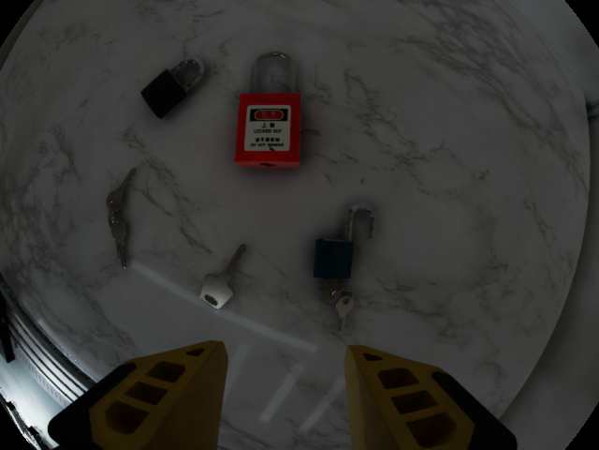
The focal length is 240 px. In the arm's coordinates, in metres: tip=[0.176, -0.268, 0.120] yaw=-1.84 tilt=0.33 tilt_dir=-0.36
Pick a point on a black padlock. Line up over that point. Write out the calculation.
Black padlock: at (165, 95)
Where the gripper would land: (287, 290)
Gap right in the picture ≈ -0.089 m
Gap up in the picture ≈ 0.139 m
Picture right, in the arm's axes = (cos(yaw), sin(yaw)) = (cos(-1.84), sin(-1.84)) = (-0.266, -0.964)
Picture up, in the arm's axes = (-sin(yaw), cos(yaw)) = (0.964, -0.266)
Move = gap right · picture right + gap up · picture up = -0.089 · (-0.266, -0.964) + 0.139 · (0.964, -0.266) = (0.158, 0.049) m
Target = tip + move = (0.176, -0.268) + (0.158, 0.049) = (0.334, -0.219) m
Length of the move = √(0.158² + 0.049²) = 0.165 m
Lined up already (within 0.02 m)? 0.165 ≥ 0.02, so no
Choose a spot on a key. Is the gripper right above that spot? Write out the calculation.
Key: at (222, 291)
Where the gripper would land: (287, 290)
Gap right in the picture ≈ -0.045 m
Gap up in the picture ≈ -0.001 m
Picture right, in the arm's axes = (cos(yaw), sin(yaw)) = (cos(-1.84), sin(-1.84)) = (-0.266, -0.964)
Picture up, in the arm's axes = (-sin(yaw), cos(yaw)) = (0.964, -0.266)
Move = gap right · picture right + gap up · picture up = -0.045 · (-0.266, -0.964) + (-0.001) · (0.964, -0.266) = (0.011, 0.044) m
Target = tip + move = (0.176, -0.268) + (0.011, 0.044) = (0.187, -0.224) m
Length of the move = √(0.011² + 0.044²) = 0.045 m
Lined up (within 0.02 m)? 0.045 ≥ 0.02, so no
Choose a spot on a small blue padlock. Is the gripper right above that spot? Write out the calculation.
Small blue padlock: at (330, 264)
Where the gripper would land: (287, 290)
Gap right in the picture ≈ 0.028 m
Gap up in the picture ≈ 0.020 m
Picture right, in the arm's axes = (cos(yaw), sin(yaw)) = (cos(-1.84), sin(-1.84)) = (-0.266, -0.964)
Picture up, in the arm's axes = (-sin(yaw), cos(yaw)) = (0.964, -0.266)
Move = gap right · picture right + gap up · picture up = 0.028 · (-0.266, -0.964) + 0.020 · (0.964, -0.266) = (0.012, -0.032) m
Target = tip + move = (0.176, -0.268) + (0.012, -0.032) = (0.188, -0.300) m
Length of the move = √(0.012² + (-0.032)²) = 0.034 m
Lined up (within 0.02 m)? 0.034 ≥ 0.02, so no
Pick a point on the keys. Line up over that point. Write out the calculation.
Keys: at (119, 192)
Where the gripper would land: (287, 290)
Gap right in the picture ≈ -0.131 m
Gap up in the picture ≈ 0.070 m
Picture right, in the arm's axes = (cos(yaw), sin(yaw)) = (cos(-1.84), sin(-1.84)) = (-0.266, -0.964)
Picture up, in the arm's axes = (-sin(yaw), cos(yaw)) = (0.964, -0.266)
Move = gap right · picture right + gap up · picture up = -0.131 · (-0.266, -0.964) + 0.070 · (0.964, -0.266) = (0.102, 0.108) m
Target = tip + move = (0.176, -0.268) + (0.102, 0.108) = (0.278, -0.160) m
Length of the move = √(0.102² + 0.108²) = 0.149 m
Lined up already (within 0.02 m)? 0.149 ≥ 0.02, so no
